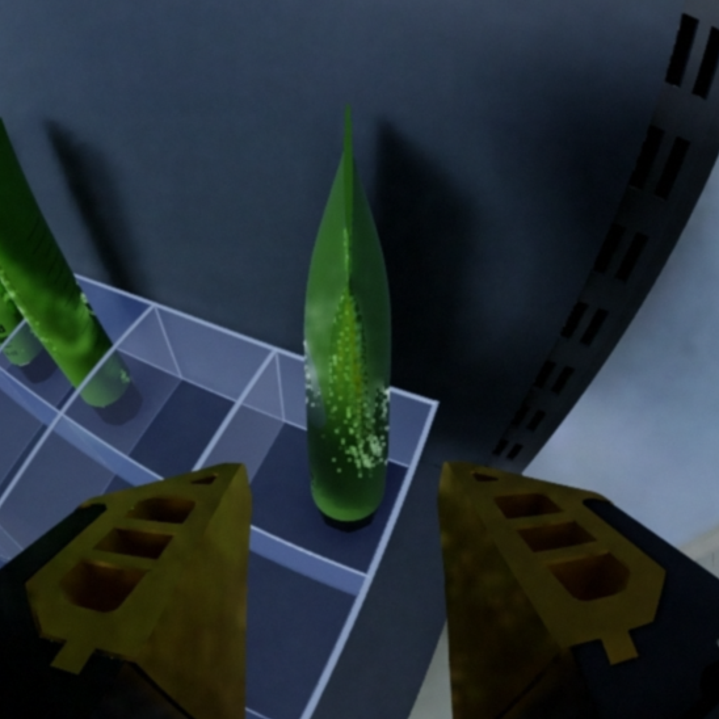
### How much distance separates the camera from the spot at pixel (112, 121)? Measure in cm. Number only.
10.6

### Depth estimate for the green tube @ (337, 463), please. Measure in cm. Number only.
10.2

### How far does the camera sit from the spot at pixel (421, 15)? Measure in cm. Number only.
6.3

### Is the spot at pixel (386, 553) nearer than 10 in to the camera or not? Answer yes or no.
Yes.

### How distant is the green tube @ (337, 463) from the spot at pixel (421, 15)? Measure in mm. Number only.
99

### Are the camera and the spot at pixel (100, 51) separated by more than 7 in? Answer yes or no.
No.

